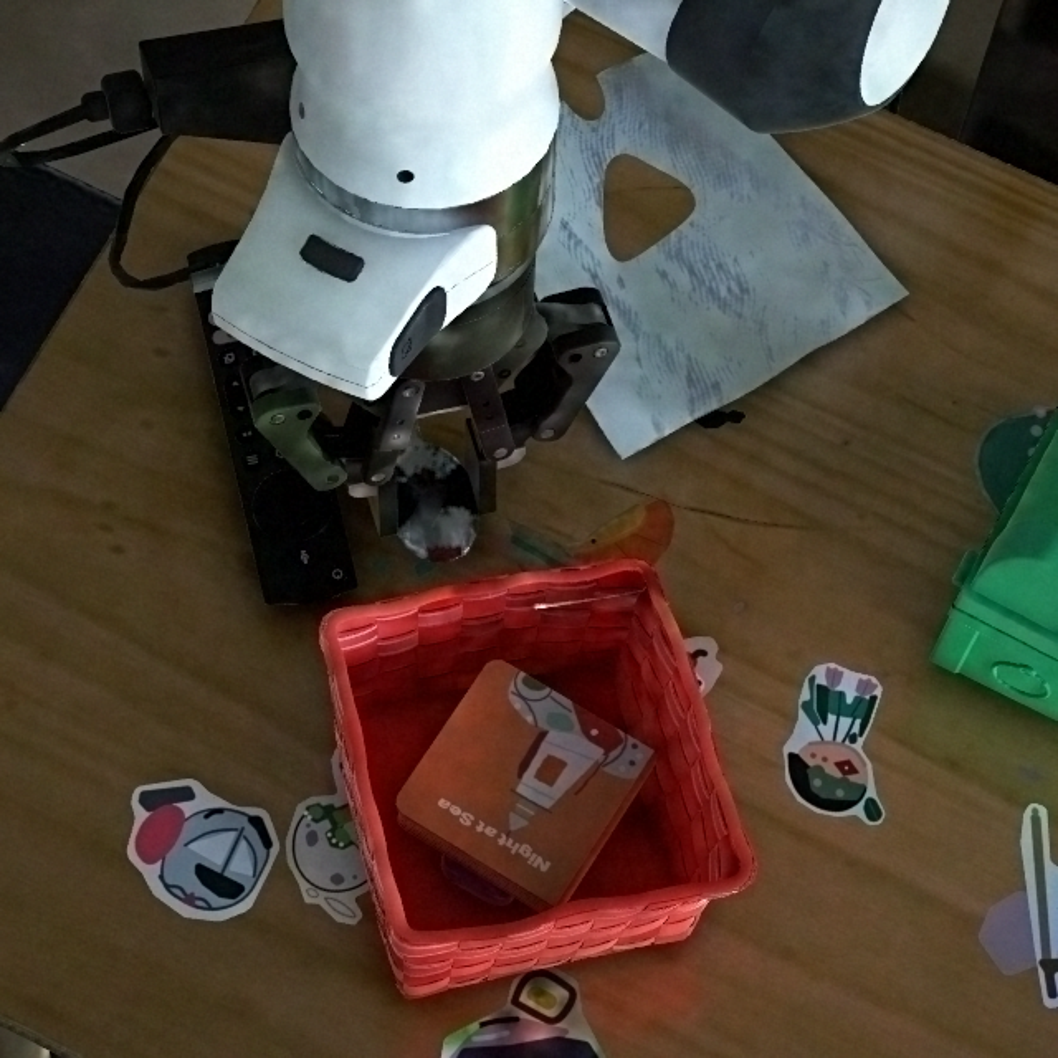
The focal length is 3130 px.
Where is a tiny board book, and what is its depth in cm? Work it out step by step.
Pixel: (534, 807)
Endpoints: (438, 734), (608, 838)
Apparent size = sqrt((608 - 438)^2 + (838 - 734)^2) = 199 px
Actual size ≈ 7.3 cm
Depth = focal length * actual size / apparent size = 3130 * 7.3 / 199 = 114.8 cm
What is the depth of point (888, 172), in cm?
130.2
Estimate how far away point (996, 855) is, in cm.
118.2
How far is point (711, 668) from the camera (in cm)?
120.6
